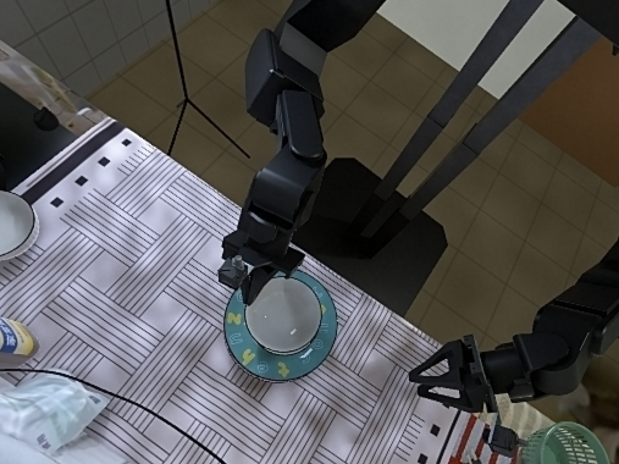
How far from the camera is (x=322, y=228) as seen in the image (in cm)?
136.2

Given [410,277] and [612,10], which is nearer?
[612,10]

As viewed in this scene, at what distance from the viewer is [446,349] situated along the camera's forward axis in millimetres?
461

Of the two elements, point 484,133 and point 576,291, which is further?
point 484,133

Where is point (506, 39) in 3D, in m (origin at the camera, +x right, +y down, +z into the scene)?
(0.316, -0.303, 0.574)

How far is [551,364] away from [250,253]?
392 millimetres

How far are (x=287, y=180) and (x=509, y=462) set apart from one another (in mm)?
677

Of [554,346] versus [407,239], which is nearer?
[554,346]

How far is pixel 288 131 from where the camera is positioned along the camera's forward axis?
0.475 m

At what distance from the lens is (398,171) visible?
0.922 meters

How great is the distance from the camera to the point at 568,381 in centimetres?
38.9

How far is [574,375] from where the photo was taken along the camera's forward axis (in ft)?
1.272

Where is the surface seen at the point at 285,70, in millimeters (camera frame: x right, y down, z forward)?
(-33, -232, 538)

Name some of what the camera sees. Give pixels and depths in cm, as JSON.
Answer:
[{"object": "green plastic basket", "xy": [546, 449], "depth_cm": 62.6}, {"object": "white ribbed bowl", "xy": [292, 308], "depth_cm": 56.8}, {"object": "white salt bag", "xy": [37, 415], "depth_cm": 42.7}]

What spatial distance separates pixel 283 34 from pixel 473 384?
1.940ft

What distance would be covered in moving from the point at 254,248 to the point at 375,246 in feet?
2.798

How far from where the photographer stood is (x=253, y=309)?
0.542 m

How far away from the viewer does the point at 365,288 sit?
4.244ft
